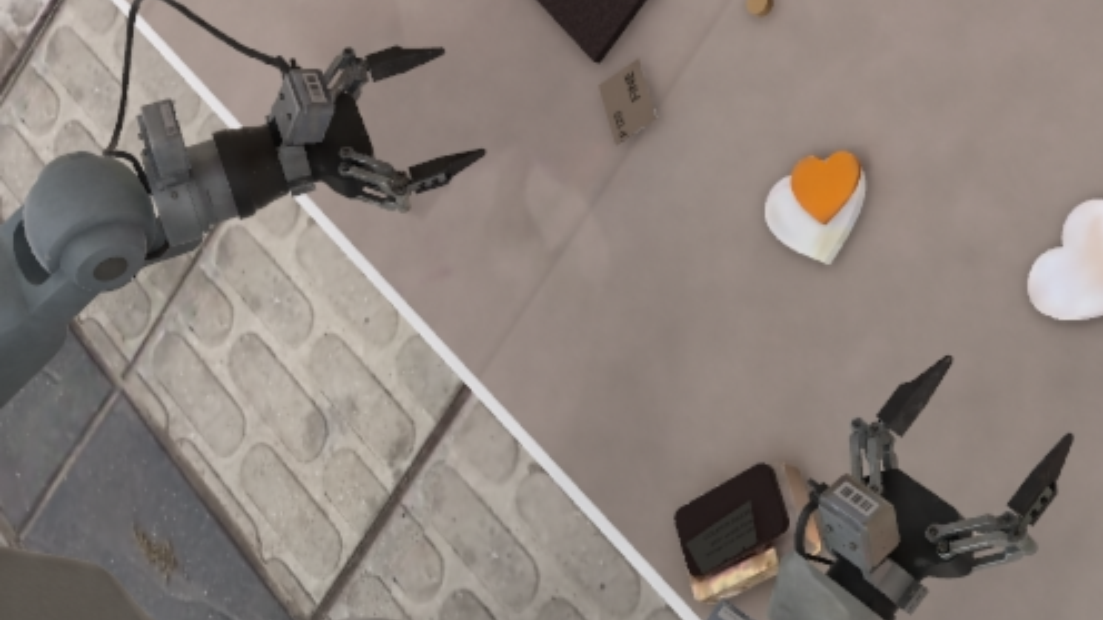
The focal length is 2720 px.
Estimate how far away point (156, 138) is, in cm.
196.0
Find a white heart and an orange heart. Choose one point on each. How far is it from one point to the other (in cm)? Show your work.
White heart: pixel (806, 230), depth ≈ 203.2 cm
Orange heart: pixel (832, 190), depth ≈ 202.0 cm
Gap in the image plane ≈ 3.6 cm
Depth gap = 203.2 - 202.0 = 1.2 cm
Distance = √(gap in the image plane² + depth gap²) = √(3.6² + 1.2²) = 3.8 cm
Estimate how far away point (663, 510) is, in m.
2.06
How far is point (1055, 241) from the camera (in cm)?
190.8
